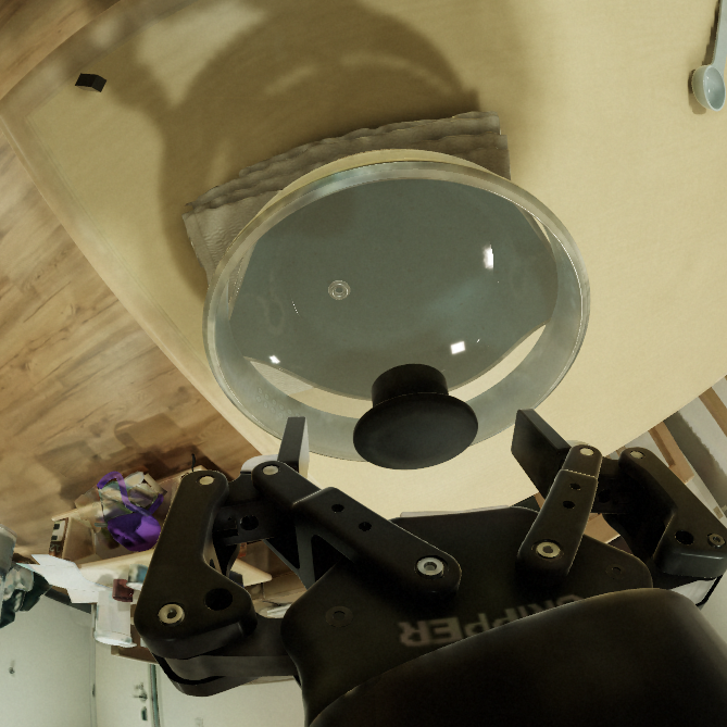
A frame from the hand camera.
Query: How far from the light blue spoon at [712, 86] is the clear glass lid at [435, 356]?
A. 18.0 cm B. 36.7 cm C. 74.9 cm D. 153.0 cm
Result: B. 36.7 cm
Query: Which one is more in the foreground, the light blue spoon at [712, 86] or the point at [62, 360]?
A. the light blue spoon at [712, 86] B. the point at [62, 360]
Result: A. the light blue spoon at [712, 86]
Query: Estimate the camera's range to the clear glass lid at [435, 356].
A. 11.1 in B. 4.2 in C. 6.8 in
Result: C. 6.8 in
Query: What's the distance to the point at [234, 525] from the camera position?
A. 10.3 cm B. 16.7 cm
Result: A. 10.3 cm
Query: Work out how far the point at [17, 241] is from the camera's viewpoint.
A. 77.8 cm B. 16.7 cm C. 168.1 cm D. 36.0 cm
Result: A. 77.8 cm
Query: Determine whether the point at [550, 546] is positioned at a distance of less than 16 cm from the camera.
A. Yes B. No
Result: A. Yes
